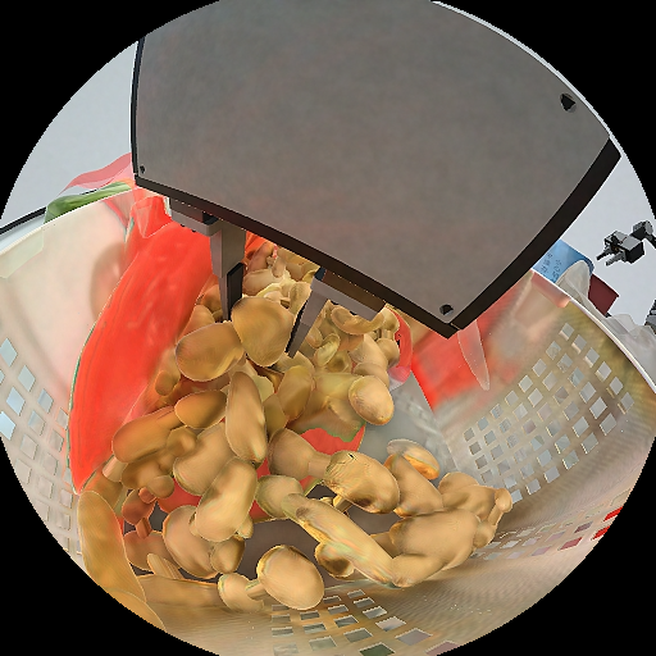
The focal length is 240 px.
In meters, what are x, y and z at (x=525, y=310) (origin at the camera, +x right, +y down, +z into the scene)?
(0.159, -0.014, 0.144)

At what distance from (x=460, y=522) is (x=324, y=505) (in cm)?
8.3

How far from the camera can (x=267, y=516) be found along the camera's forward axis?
105 mm

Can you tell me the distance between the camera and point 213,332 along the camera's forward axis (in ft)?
0.41

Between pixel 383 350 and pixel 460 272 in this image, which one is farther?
pixel 383 350

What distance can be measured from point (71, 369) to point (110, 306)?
49 millimetres

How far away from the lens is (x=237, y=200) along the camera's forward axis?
6.5 cm

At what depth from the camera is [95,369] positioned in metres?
0.09

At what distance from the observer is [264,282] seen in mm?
250

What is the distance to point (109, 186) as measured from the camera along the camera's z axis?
0.30 meters

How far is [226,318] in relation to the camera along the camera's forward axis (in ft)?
0.50

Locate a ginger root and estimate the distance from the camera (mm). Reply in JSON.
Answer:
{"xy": [199, 352], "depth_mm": 112}

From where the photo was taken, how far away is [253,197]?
0.06m

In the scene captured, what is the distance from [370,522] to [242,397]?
124mm

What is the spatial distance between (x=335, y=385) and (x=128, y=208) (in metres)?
0.24

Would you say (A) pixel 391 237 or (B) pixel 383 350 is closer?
(A) pixel 391 237

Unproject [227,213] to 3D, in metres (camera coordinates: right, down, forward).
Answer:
(-0.034, -0.039, 0.070)

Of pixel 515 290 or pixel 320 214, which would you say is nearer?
pixel 320 214
